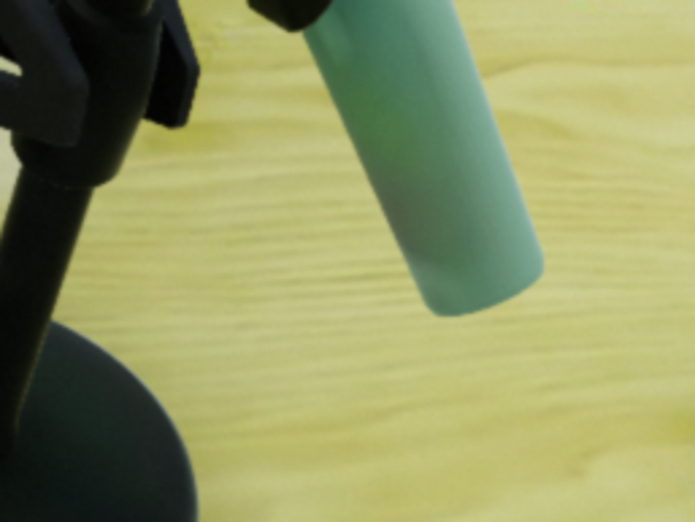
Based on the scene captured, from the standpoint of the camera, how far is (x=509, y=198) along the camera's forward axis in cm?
43.9

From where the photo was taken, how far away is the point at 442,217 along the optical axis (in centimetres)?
43.5

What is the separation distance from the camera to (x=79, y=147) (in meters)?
0.471

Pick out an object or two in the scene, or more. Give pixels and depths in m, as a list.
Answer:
- teal microphone (396, 131): 0.430 m

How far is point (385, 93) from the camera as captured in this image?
42.8cm

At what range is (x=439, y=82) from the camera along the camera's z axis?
428mm

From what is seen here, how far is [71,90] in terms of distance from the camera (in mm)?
453

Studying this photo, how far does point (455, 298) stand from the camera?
0.441 metres

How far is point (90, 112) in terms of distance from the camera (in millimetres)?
465
